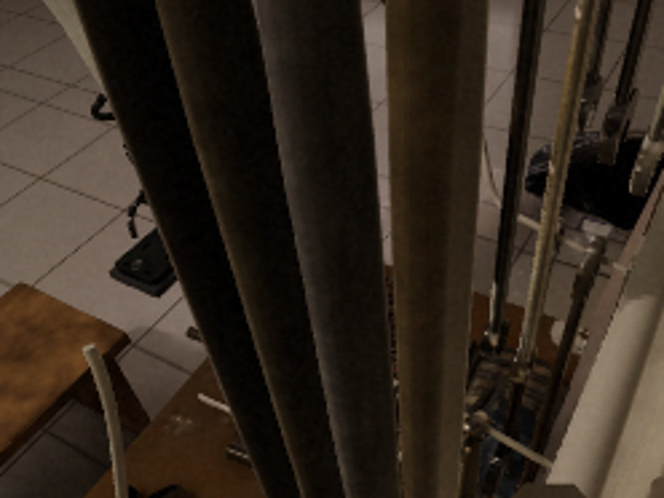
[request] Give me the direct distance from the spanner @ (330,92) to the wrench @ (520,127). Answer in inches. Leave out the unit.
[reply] 6.5
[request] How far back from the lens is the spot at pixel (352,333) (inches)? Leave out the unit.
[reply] 2.5
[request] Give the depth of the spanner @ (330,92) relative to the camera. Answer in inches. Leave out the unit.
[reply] 1.9
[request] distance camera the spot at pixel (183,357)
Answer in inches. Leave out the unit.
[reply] 50.6
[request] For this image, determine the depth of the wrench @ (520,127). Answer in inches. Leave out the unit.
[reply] 7.9
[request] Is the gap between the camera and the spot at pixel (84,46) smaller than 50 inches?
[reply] yes
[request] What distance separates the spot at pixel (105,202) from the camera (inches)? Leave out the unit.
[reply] 67.2
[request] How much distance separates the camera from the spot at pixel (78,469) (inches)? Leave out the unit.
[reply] 44.1
